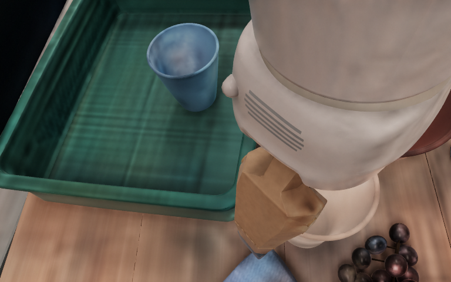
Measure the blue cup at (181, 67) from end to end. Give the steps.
Physical size ≈ 9.1 cm
Edge pixels: (180, 104), (184, 23)
Size in the image = sqrt((184 - 180)^2 + (104 - 23)^2) = 81 px
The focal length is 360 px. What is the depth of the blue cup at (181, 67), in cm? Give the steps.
Depth = focal length * physical size / size in the image = 360 * 9.1 / 81 = 40.4 cm
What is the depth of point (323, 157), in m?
0.135
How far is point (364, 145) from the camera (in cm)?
12.2
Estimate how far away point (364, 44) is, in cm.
9.2
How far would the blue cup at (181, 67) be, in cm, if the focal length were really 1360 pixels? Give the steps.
Depth = focal length * physical size / size in the image = 1360 * 9.1 / 81 = 152.8 cm
